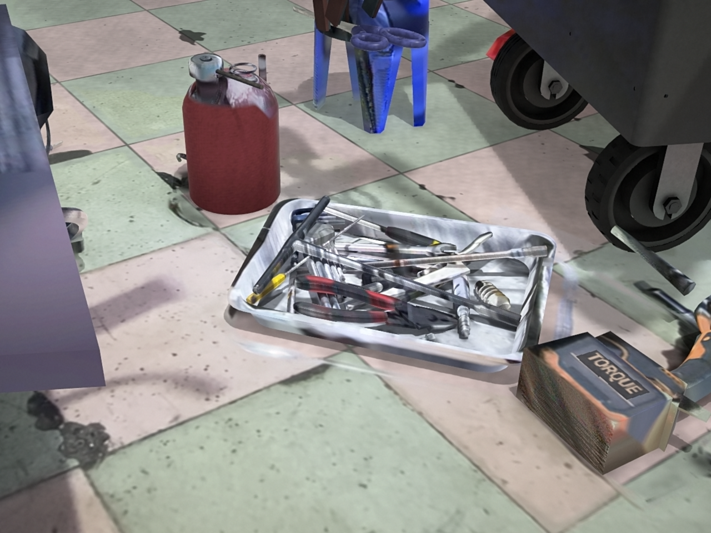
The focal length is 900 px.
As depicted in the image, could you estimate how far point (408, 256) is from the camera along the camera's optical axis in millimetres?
1092

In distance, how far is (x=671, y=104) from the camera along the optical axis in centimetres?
91.3

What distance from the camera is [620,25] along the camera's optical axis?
93.9cm

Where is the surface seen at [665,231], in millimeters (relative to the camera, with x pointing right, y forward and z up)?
(385, 1115, 43)

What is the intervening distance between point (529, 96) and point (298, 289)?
0.552 meters

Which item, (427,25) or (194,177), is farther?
(427,25)

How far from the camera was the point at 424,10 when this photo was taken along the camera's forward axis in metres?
1.332

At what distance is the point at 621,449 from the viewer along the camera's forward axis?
31.72 inches

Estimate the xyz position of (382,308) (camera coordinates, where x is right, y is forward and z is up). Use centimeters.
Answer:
(3.1, 100.5, -4.7)

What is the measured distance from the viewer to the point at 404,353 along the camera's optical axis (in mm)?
943

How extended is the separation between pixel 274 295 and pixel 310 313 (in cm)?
10.3

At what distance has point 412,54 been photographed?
1.351 m

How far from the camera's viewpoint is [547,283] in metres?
1.007

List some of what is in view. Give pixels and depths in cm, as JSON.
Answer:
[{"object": "blue handled scissors", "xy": [361, 39], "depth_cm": 100.8}, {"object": "red handled pliers", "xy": [406, 312], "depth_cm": 97.3}, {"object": "red canister", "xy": [198, 63], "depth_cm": 108.4}, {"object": "red metal can", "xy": [246, 164], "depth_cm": 114.7}]

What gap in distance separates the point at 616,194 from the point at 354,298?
35.4 cm

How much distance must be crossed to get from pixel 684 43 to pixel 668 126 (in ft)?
0.289
